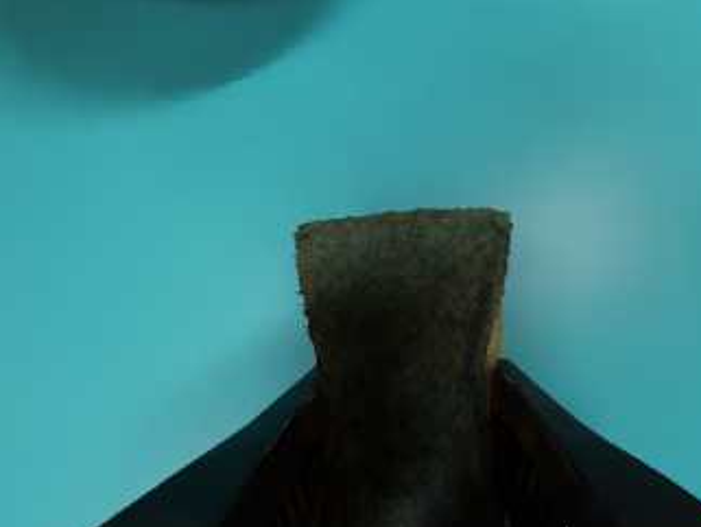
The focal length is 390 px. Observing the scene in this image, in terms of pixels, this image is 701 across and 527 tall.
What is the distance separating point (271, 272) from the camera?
13.6 centimetres

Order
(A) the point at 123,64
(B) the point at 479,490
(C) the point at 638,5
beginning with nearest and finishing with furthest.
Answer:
(B) the point at 479,490, (C) the point at 638,5, (A) the point at 123,64

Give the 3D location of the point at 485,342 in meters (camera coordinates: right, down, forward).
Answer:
(0.032, 0.019, 0.085)

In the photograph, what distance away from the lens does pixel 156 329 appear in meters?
0.141

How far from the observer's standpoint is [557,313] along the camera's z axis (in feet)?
0.379

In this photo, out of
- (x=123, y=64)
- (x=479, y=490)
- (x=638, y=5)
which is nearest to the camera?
(x=479, y=490)

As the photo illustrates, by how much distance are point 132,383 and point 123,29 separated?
12.5 cm

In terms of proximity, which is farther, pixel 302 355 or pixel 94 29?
pixel 94 29

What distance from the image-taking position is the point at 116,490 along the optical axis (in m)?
0.136

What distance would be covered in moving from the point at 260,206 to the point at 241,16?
0.071m

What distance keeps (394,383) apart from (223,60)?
0.426 ft

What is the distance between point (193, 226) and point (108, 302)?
0.122ft

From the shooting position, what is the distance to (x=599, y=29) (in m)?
0.126

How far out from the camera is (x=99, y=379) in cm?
14.2

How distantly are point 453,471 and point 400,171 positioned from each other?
0.304ft

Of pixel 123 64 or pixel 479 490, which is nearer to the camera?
pixel 479 490

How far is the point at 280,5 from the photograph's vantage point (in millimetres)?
150

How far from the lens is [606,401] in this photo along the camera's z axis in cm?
10.9

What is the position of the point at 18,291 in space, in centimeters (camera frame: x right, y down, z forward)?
(-10.7, 1.0, 15.2)

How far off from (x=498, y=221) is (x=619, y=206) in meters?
0.065

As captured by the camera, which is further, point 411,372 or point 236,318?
point 236,318

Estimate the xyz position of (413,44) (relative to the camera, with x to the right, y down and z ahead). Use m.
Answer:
(0.025, -0.077, 0.138)

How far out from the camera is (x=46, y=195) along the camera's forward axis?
0.156m
